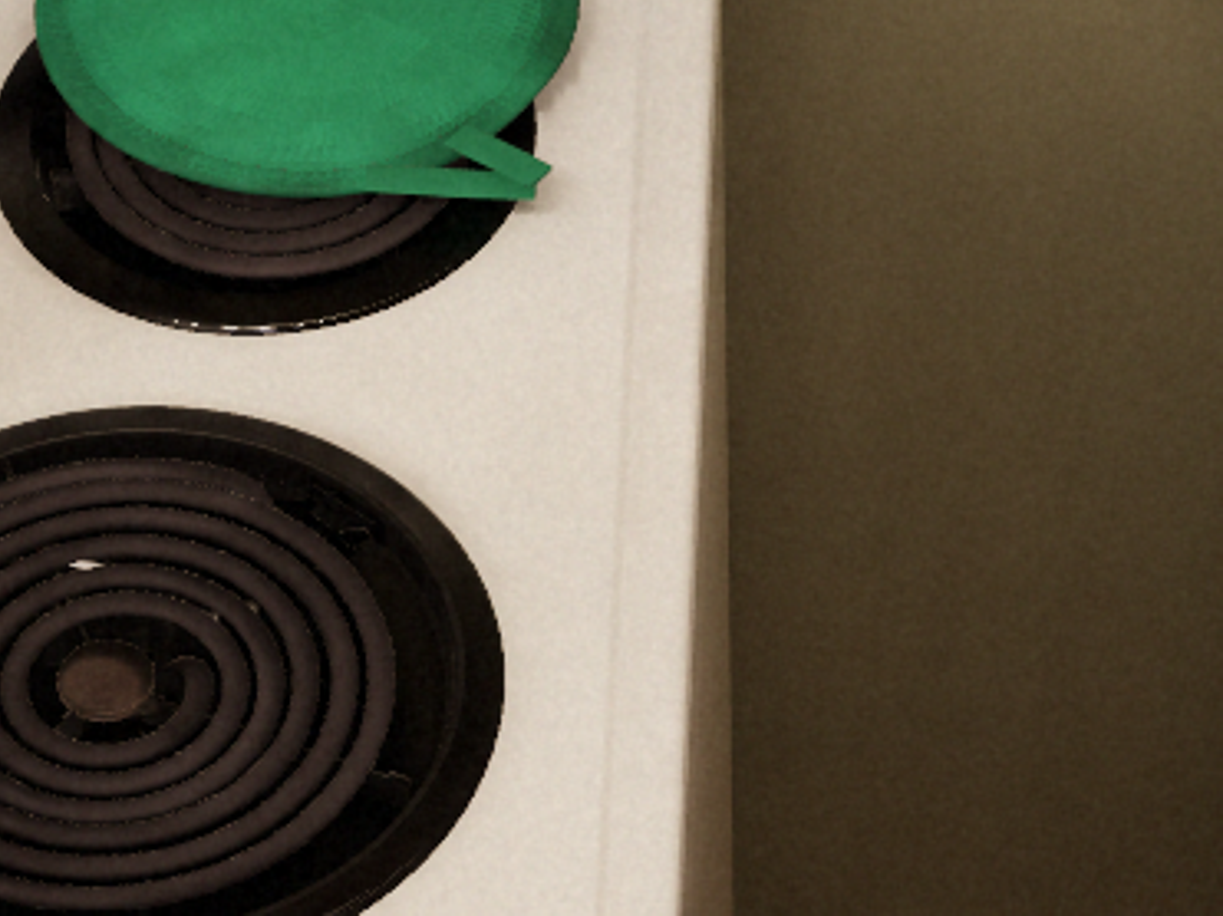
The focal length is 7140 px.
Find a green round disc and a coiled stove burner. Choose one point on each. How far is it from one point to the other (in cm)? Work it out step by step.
Green round disc: pixel (196, 37), depth: about 252.7 cm
Coiled stove burner: pixel (364, 229), depth: about 247.4 cm
Gap across the image: about 8.9 cm
Depth gap = 252.7 - 247.4 = 5.3 cm
Straight-line distance = sqrt(gap across the image^2 + depth gap^2) = sqrt(8.9^2 + 5.3^2) = 10.4 cm
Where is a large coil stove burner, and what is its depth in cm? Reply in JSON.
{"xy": [90, 690], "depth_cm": 234.0}
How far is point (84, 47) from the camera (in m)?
2.529
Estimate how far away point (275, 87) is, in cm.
250.9
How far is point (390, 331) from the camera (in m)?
2.455
